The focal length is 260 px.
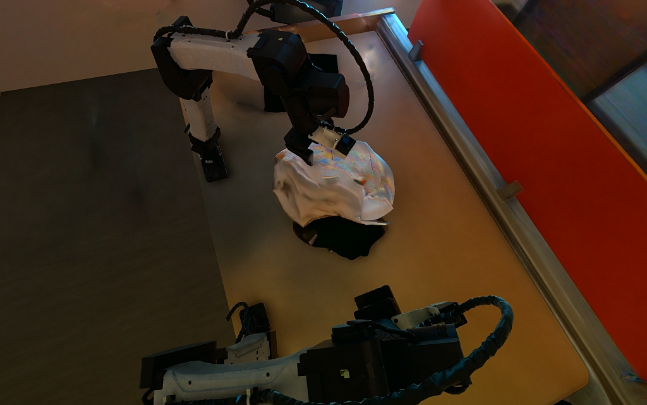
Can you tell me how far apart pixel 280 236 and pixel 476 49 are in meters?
0.878

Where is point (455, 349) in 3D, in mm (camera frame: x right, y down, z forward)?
(126, 140, 250)

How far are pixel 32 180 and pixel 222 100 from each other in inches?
59.25

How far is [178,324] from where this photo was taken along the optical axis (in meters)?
1.373

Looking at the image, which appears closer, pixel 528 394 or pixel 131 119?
pixel 528 394

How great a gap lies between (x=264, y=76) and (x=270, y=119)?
1.929ft

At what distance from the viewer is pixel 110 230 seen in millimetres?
1521

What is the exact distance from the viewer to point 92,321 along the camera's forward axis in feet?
4.410

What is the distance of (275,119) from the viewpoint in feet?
3.317

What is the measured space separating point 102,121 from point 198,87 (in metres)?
1.766

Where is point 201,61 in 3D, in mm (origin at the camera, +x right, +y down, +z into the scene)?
(-222, -255, 478)

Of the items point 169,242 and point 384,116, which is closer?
point 384,116

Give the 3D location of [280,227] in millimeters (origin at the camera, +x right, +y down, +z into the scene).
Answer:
(-139, 81, 854)

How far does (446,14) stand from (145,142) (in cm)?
184.1

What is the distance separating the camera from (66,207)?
154.9 centimetres

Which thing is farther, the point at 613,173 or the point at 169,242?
the point at 169,242

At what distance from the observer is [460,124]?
1.014m

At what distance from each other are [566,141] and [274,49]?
776mm

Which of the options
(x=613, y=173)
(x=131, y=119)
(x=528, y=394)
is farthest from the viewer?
(x=131, y=119)

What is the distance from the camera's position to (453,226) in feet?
2.979

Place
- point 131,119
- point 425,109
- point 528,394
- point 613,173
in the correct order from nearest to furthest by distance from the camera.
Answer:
point 613,173 < point 528,394 < point 425,109 < point 131,119

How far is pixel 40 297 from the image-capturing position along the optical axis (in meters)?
1.364

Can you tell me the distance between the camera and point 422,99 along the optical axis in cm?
111.1
